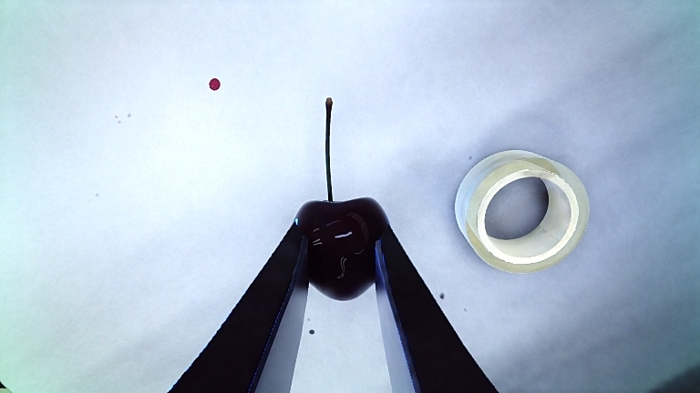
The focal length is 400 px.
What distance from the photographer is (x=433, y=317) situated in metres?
0.081

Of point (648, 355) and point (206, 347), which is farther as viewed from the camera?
point (648, 355)

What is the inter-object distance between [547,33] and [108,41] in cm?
15.1

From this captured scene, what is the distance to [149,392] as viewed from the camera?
179 millimetres

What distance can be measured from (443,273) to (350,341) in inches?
1.95

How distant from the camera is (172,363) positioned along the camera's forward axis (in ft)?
0.573

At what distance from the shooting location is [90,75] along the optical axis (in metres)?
0.142

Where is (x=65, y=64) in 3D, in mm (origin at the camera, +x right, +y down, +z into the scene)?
(-101, -47, 141)

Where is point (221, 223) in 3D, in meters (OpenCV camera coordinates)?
(-0.051, 0.011, 0.156)

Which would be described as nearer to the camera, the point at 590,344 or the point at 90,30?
the point at 90,30

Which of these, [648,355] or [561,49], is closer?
[561,49]

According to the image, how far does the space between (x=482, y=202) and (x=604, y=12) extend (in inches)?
2.95

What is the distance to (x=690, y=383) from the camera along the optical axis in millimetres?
170

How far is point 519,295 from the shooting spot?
0.527ft

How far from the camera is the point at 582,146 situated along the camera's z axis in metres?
0.144

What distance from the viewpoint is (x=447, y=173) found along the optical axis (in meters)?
0.148

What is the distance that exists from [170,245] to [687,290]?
0.207 m
